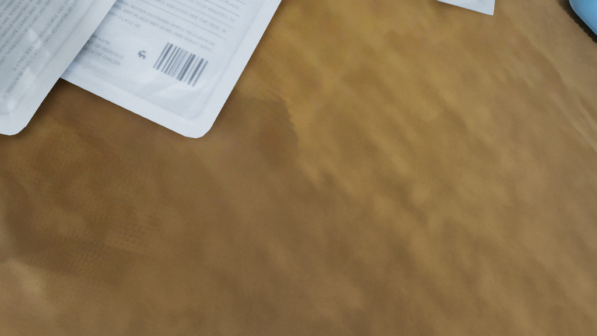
<question>what depth is pixel (67,56) at
a: 20.8 centimetres b: 35.6 centimetres</question>
<answer>a: 20.8 centimetres</answer>
<question>Find the real distance, not the image one, between pixel (89,87) and pixel (109,83).</question>
<answer>0.8 centimetres.</answer>
<question>depth from camera for pixel (88,33)
a: 21.2 centimetres b: 11.8 centimetres c: 37.9 centimetres d: 6.6 centimetres</question>
<answer>a: 21.2 centimetres</answer>
<question>How far from the camera would you say pixel (89,87) is?
a: 10.9 centimetres b: 40.3 centimetres c: 21.0 centimetres</question>
<answer>c: 21.0 centimetres</answer>
<question>Pixel (3,84) is how far from the camera?
a: 20.3 centimetres b: 35.4 centimetres c: 61.8 centimetres</question>
<answer>a: 20.3 centimetres</answer>
<question>What distance separates pixel (1,70) from the camera?
a: 12.0 centimetres b: 20.4 centimetres c: 35.0 centimetres d: 59.8 centimetres</question>
<answer>b: 20.4 centimetres</answer>
<question>I want to know how far pixel (228,73) is from the camera.
a: 93.6 centimetres b: 57.6 centimetres c: 21.9 centimetres d: 35.5 centimetres</question>
<answer>c: 21.9 centimetres</answer>
<question>Estimate depth: pixel (109,83).
a: 31.0 centimetres b: 21.2 centimetres</question>
<answer>b: 21.2 centimetres</answer>
